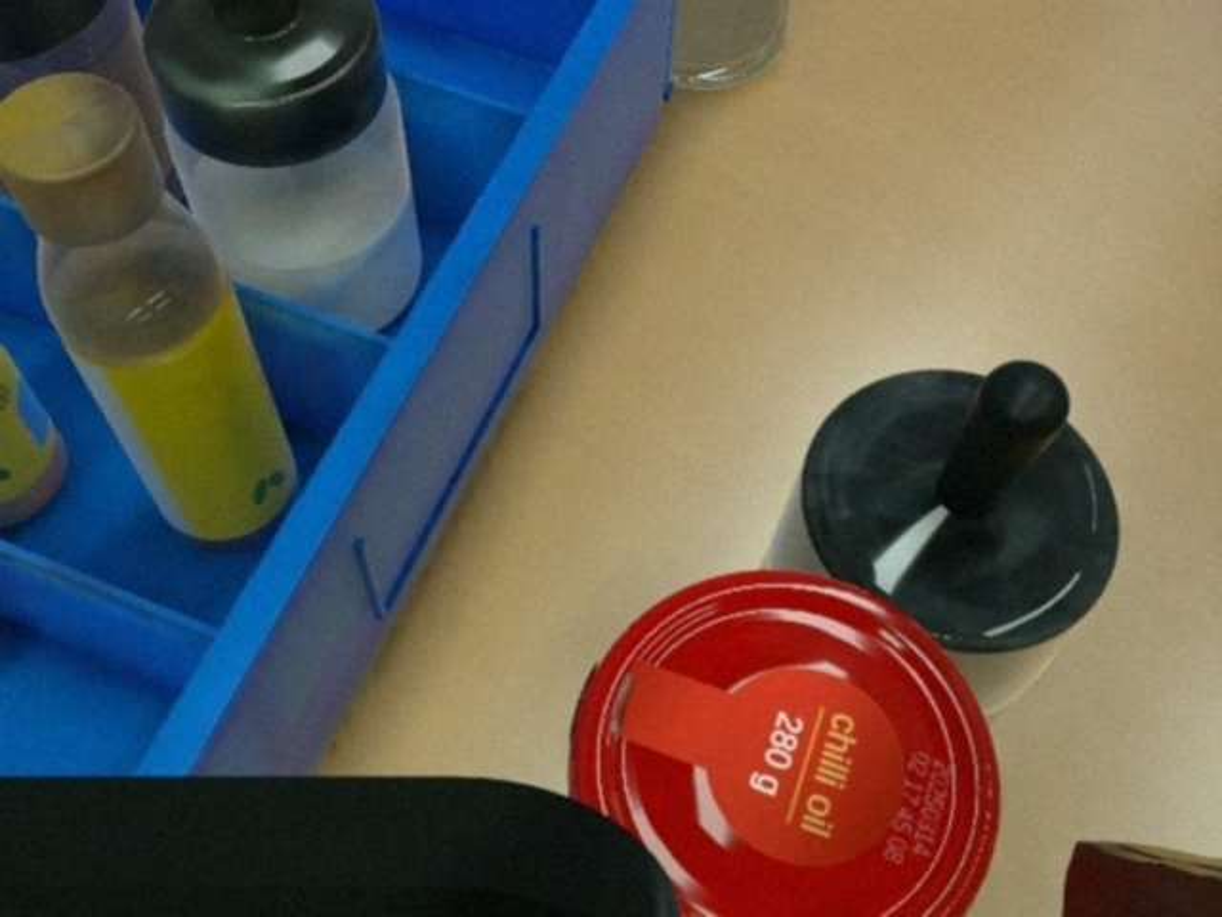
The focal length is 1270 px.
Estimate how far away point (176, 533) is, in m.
0.350
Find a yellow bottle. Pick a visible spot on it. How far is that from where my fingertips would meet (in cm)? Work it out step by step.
Where the fingertips would meet: pixel (696, 826), depth: about 13.9 cm
Yellow bottle: pixel (195, 344), depth: about 26.8 cm
Forward = object depth - fingertip depth = 26.8 - 13.9 = 12.9 cm
Right of the fingertips: about -9.7 cm
Down from the fingertips: about -6.4 cm
Total distance = sqrt(forward^2 + right^2 + down^2) = sqrt(12.9^2 + (-9.7)^2 + (-6.4)^2) = 17.4 cm
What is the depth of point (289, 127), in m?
0.303
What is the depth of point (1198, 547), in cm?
36.8
